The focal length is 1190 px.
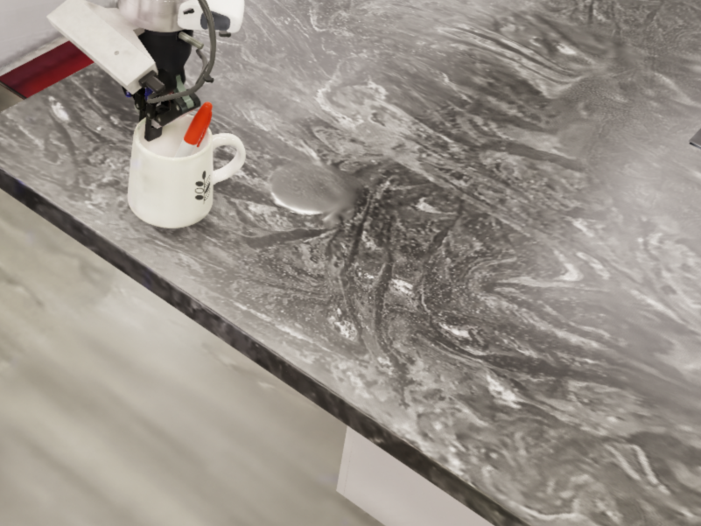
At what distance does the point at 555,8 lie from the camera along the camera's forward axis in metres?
1.911

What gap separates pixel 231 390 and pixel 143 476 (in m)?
0.277

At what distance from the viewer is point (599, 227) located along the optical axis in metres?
1.530

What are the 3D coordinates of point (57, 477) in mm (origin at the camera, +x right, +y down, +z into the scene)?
(-569, 417, 2320)

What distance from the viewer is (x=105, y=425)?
7.938 ft

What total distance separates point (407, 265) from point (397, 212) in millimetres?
97

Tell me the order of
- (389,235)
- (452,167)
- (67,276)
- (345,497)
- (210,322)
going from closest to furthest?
(210,322), (389,235), (452,167), (345,497), (67,276)

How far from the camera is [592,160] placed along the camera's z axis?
1.629m

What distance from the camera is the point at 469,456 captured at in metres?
1.243

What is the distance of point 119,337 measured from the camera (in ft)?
8.503

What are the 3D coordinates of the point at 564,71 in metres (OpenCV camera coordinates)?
(0.324, -0.289, 1.781)

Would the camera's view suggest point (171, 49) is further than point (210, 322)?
No

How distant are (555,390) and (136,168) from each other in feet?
1.757

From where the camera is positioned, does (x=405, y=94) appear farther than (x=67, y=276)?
No

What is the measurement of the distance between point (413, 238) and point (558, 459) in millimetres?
357

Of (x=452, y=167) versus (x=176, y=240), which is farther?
(x=452, y=167)

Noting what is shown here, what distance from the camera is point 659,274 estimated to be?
4.845 feet

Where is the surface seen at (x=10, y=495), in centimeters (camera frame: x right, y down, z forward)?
(-64.9, 44.4, 228.0)

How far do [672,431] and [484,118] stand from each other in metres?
0.566

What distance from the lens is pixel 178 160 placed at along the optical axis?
4.361ft

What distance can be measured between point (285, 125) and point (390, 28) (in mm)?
304

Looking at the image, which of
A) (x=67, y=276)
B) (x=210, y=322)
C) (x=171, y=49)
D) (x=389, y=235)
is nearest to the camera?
(x=171, y=49)

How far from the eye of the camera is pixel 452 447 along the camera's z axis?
1.249 meters
